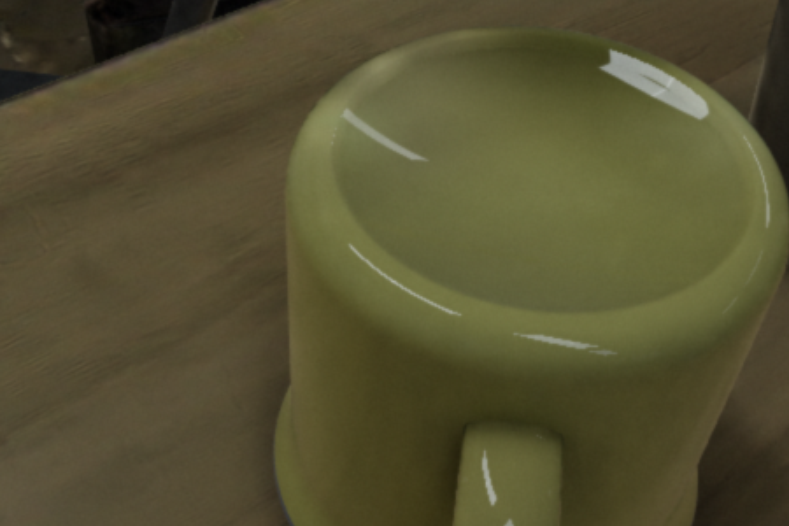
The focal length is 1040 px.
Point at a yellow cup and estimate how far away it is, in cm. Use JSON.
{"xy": [484, 279], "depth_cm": 15.6}
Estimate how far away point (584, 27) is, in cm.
35.0
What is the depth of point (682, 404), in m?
0.163
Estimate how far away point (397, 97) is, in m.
0.184
